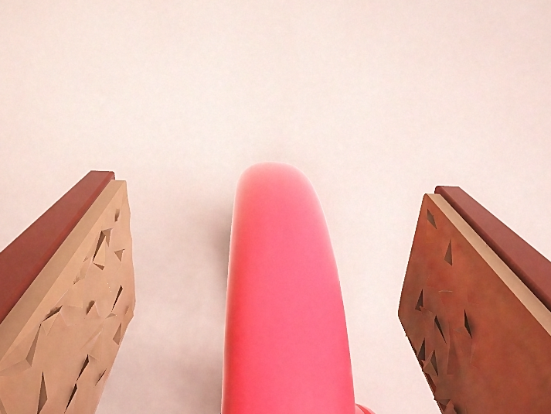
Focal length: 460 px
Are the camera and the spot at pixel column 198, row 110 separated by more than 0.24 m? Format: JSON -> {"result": false}
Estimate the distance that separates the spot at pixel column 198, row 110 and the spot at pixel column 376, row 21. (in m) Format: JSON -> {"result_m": 0.052}
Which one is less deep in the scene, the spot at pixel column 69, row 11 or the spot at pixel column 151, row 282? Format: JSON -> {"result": "spot at pixel column 69, row 11"}
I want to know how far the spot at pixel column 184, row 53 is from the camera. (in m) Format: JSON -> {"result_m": 0.126}
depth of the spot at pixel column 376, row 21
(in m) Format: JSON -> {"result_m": 0.116}
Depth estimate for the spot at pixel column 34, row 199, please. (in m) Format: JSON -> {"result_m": 0.148}
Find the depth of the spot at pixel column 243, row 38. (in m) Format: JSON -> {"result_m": 0.123}
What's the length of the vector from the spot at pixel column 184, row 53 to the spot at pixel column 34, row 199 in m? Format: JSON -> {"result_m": 0.071}
